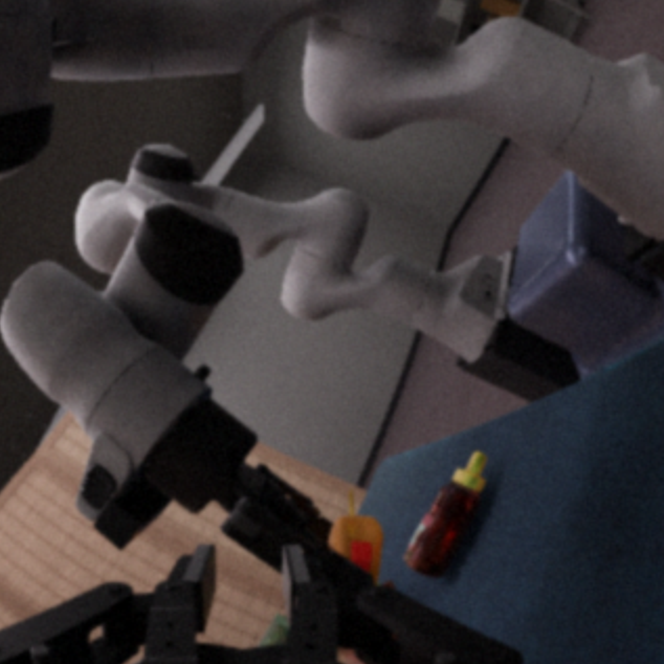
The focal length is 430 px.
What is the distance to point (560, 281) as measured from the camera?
519mm

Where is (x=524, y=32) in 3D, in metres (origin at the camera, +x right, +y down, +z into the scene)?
(0.167, -0.233, 0.268)

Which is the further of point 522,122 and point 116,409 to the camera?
point 522,122

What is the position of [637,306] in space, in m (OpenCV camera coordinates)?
(0.412, -0.027, 0.483)

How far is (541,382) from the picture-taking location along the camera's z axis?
731mm

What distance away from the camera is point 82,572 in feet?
3.250

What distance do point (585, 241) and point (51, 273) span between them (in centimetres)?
57.2

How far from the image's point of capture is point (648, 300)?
473 millimetres

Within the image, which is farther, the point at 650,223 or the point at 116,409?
the point at 650,223

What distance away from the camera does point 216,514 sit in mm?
1275

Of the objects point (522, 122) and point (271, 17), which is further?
point (522, 122)

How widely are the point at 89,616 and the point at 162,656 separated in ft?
0.107

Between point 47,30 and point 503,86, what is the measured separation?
33.6 centimetres

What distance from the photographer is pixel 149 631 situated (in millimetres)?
81

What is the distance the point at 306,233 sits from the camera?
0.733m

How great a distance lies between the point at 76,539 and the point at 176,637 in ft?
4.388

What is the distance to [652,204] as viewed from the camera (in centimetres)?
30.4

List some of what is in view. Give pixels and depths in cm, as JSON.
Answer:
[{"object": "dark red bottle", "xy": [432, 533], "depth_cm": 47.5}, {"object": "yellow tape measure", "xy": [363, 533], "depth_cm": 28.1}]
